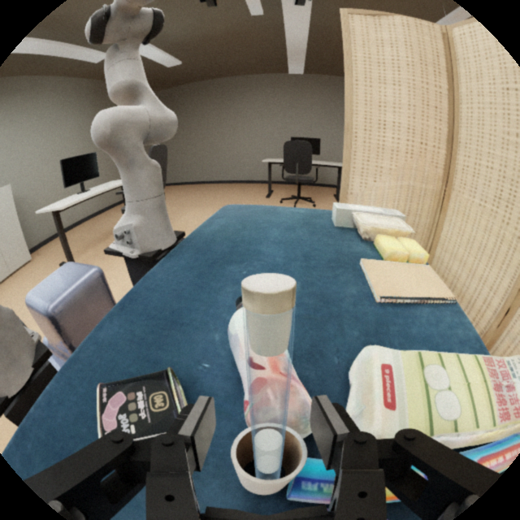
fingertip plane to the paper tube at (x=298, y=455) (centimeters): 2.0
the brown spiral notebook at (x=390, y=290) forward separation from fingertips along the gripper's axis (centimeters): 28.9
the paper tube at (x=298, y=455) lateral side relative to the gripper: right
the spot at pixel (x=166, y=407) distance from lens (centimeters): 16.7
planar fingertip move to the brown spiral notebook at (x=390, y=290) (centimeters; count right and down as positive): (+25.6, -4.6)
